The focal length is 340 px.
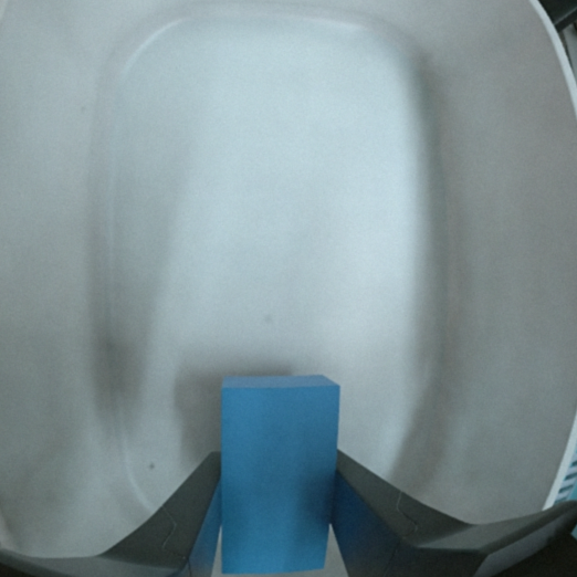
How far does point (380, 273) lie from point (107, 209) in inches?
4.02

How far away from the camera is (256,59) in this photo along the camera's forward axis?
0.112 metres

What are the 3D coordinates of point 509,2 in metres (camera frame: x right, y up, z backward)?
(0.078, 0.088, -0.068)

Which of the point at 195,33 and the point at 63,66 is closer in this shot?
the point at 63,66

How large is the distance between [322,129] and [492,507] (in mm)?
156

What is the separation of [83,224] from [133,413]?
7.3cm

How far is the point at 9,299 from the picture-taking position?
2.47 inches

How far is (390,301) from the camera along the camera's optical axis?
0.127 meters

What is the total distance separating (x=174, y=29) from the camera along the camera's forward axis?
4.09 inches

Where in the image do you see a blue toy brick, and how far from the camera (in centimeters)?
(284, 527), 8.5 centimeters

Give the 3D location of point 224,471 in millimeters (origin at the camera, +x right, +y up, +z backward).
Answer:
(-16, -50, -84)

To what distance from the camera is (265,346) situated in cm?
12.1

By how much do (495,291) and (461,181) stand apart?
44 millimetres

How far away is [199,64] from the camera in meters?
0.109

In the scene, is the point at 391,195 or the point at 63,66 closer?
the point at 63,66

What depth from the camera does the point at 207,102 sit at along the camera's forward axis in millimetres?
111

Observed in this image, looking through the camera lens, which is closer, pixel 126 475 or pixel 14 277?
pixel 14 277

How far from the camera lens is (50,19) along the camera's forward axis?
0.058 meters
